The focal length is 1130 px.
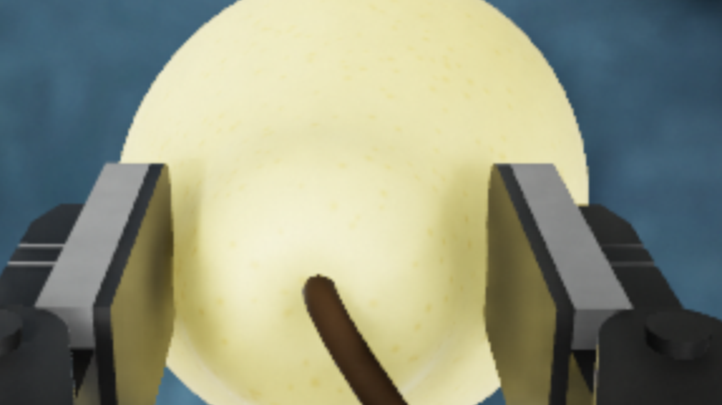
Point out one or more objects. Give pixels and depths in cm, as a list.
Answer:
- yellow pear [300,217]: 11.7 cm

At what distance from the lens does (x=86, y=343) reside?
0.098m

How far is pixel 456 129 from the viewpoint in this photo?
0.453 feet

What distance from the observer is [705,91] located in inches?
8.77

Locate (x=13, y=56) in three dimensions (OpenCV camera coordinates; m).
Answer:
(-0.068, -0.029, 0.218)

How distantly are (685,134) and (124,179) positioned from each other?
0.445 feet

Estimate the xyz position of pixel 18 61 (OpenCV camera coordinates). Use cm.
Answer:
(-6.7, -2.8, 21.8)

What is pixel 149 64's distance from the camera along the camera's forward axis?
219 mm

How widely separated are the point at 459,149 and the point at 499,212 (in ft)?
0.042

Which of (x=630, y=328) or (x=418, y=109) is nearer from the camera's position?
(x=630, y=328)

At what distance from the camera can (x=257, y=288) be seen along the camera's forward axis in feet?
0.388

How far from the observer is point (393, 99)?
13.7 cm

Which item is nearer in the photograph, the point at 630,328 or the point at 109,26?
the point at 630,328

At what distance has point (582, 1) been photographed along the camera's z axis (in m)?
0.220

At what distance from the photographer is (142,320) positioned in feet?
0.372

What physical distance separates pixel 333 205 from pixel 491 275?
2.5 centimetres

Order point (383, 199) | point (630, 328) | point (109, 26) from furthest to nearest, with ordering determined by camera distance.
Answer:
point (109, 26) → point (383, 199) → point (630, 328)

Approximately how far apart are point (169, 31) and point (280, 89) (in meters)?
0.086
